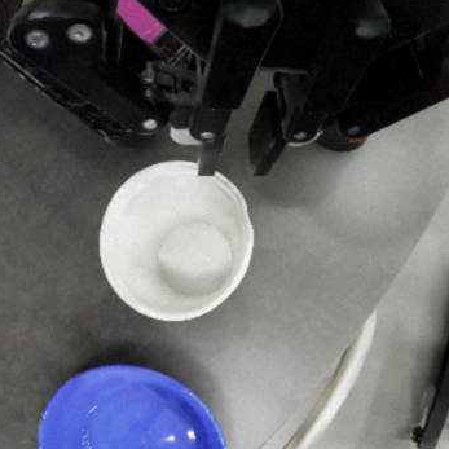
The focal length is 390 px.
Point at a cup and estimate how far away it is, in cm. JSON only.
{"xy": [159, 236], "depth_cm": 27.3}
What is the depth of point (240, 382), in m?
0.269
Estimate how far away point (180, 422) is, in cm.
26.5
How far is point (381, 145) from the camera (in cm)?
29.9
